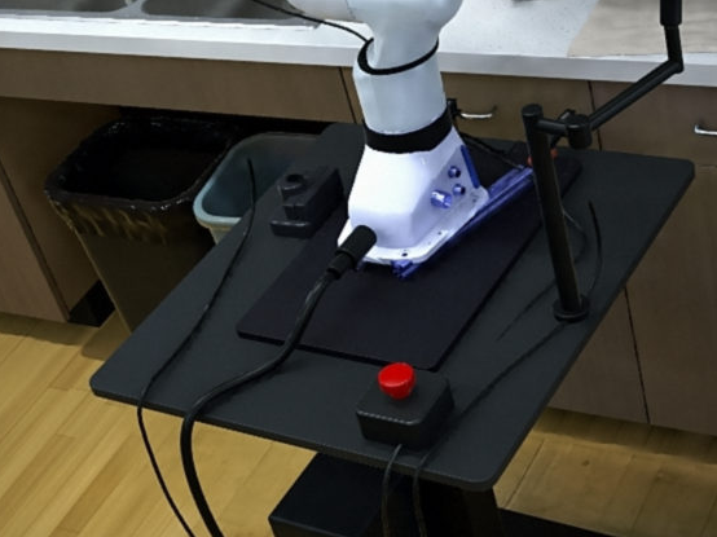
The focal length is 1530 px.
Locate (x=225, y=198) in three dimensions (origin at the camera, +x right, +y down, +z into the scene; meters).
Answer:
(-0.253, -0.133, 2.914)

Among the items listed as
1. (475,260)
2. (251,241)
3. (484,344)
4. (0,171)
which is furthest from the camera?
(0,171)

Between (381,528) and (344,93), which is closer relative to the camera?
(381,528)

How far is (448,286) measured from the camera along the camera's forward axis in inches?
77.59

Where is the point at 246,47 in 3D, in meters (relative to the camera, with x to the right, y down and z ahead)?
(-0.184, -0.365, 2.524)

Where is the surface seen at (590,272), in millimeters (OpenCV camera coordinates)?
(295, 5, 1947)

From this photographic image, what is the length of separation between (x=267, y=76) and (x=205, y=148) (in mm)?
522

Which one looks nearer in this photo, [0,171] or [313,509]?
[313,509]

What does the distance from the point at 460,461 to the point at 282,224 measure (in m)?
0.56

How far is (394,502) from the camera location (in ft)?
7.31

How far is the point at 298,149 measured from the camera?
2943mm

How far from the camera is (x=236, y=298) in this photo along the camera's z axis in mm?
2082

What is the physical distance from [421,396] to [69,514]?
1437mm

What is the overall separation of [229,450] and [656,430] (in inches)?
32.91

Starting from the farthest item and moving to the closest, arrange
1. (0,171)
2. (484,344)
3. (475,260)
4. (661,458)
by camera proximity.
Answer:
(0,171)
(661,458)
(475,260)
(484,344)

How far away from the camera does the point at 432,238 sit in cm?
201.0

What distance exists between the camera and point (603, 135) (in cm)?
233.5

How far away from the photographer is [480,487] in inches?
66.82

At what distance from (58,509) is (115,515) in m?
0.13

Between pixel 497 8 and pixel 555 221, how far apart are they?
2.294ft

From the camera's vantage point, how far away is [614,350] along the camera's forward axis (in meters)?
2.62

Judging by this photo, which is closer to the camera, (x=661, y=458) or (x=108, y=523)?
(x=661, y=458)

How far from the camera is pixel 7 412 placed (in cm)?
330.7
